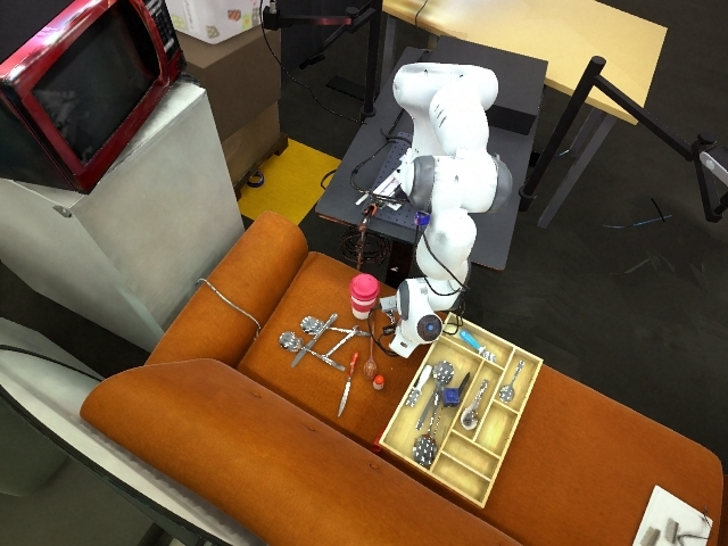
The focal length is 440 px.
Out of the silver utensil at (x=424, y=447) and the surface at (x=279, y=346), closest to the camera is the silver utensil at (x=424, y=447).
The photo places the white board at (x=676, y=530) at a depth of 1.20 meters.
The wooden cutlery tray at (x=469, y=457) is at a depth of 1.19 meters.
